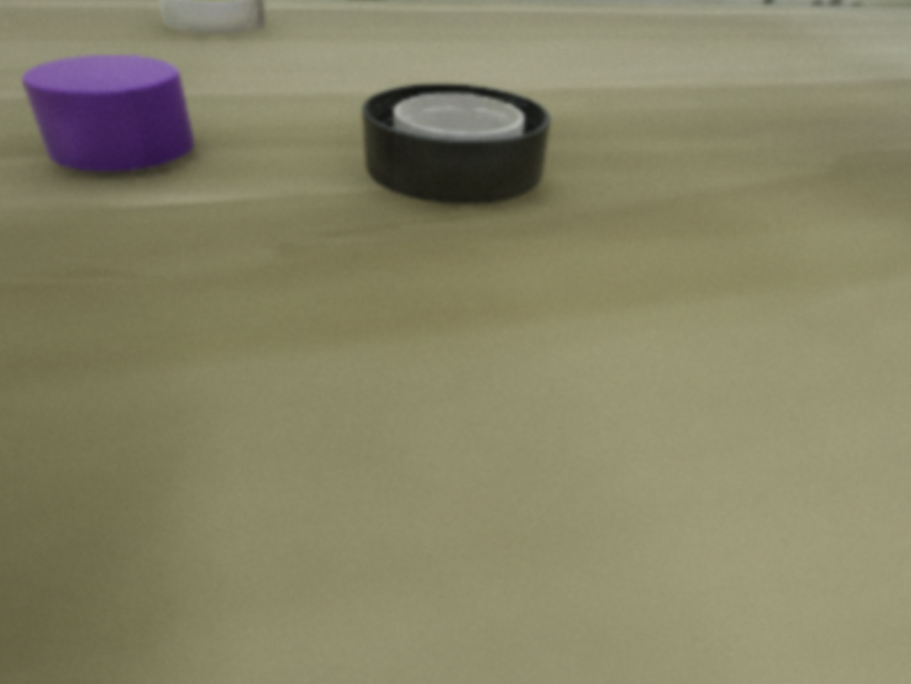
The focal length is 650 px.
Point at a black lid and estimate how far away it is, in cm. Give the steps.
Position in the image: (426, 169)
Endpoints: (363, 136), (546, 151)
Size in pixels = sqrt((546 - 363)^2 + (151 - 136)^2) = 184 px
Real size ≈ 4.1 cm
Depth = focal length * real size / size in pixels = 650 * 4.1 / 184 = 14.5 cm
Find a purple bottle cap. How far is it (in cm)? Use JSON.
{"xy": [143, 130], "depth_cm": 14.1}
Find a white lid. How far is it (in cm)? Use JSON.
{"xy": [256, 17], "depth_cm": 25.9}
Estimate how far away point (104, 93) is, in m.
0.133
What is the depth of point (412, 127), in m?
0.141
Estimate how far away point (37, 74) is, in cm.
13.8
